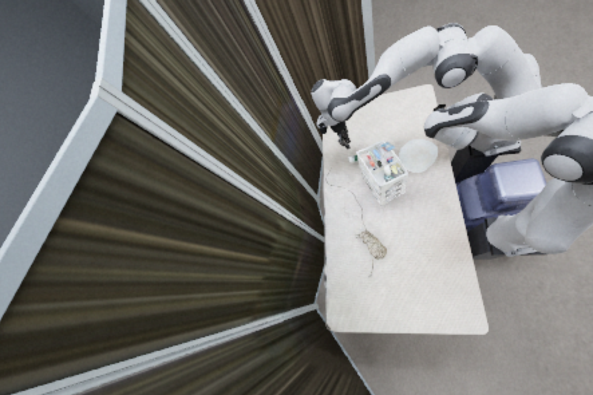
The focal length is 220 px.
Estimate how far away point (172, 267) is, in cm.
56.8
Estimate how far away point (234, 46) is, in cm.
93.9
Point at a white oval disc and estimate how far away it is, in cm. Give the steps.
Pixel: (411, 160)
Edge pixels: (406, 143), (429, 166)
Size in the image = √((429 − 406)² + (166 − 143)²) = 33 px
Physical size ≈ 18.6 cm
Depth = focal length × physical size ÷ size in the image = 220 × 18.6 ÷ 33 = 124.0 cm
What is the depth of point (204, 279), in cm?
67.4
